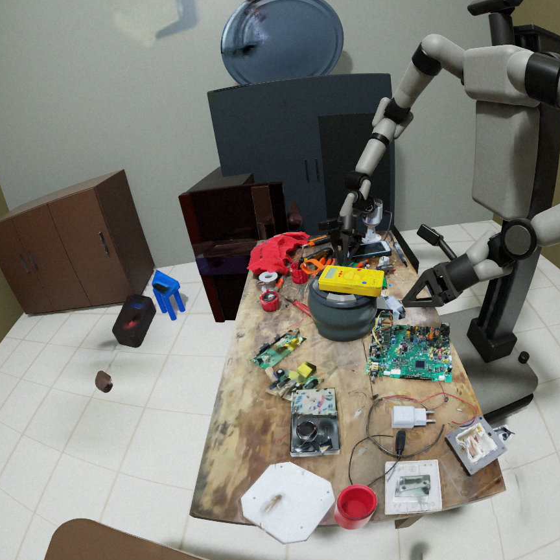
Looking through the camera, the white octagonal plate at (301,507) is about 14.6in away.
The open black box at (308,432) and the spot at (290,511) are 5.5in apart.
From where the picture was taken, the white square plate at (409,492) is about 13.8in away.
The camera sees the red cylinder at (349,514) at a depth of 13.7in.
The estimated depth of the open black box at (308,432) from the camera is 18.2in.
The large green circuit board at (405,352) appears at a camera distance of 23.6in.
